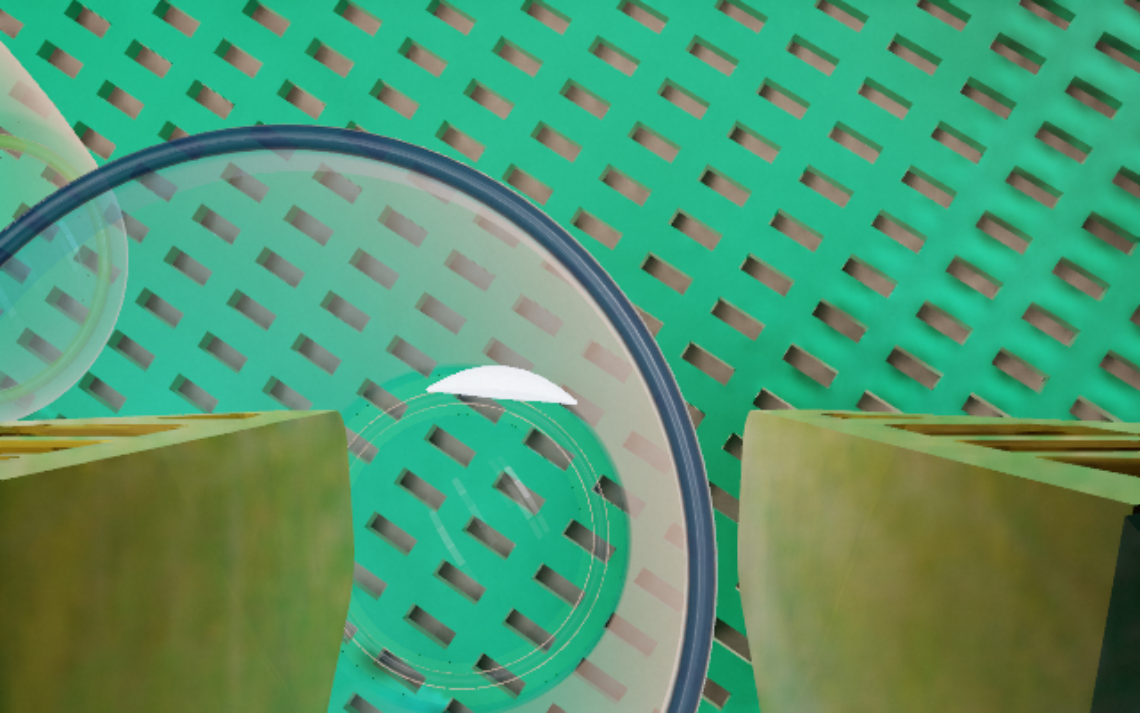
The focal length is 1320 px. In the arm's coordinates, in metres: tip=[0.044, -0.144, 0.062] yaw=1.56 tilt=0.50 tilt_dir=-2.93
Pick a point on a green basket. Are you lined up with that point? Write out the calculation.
Green basket: pixel (624, 114)
Where the gripper would land: (618, 494)
Error right in the image ≈ -0.001 m
Error up in the image ≈ 0.054 m
Image right, in the arm's axes = (cos(yaw), sin(yaw)) = (cos(1.56), sin(1.56)) = (0.011, 1.000)
Image up, in the arm's axes = (-sin(yaw), cos(yaw)) = (-1.000, 0.011)
Move = error right × image right + error up × image up = -0.001 × (0.011, 1.000) + 0.054 × (-1.000, 0.011) = (-0.054, 0.000) m
New position = tip + move = (0.044, -0.144) + (-0.054, 0.000) = (-0.010, -0.144) m
Length of the move = √((-0.054)² + 0.000²) = 0.054 m
Lined up (within 0.02 m)? 0.054 ≥ 0.02, so no
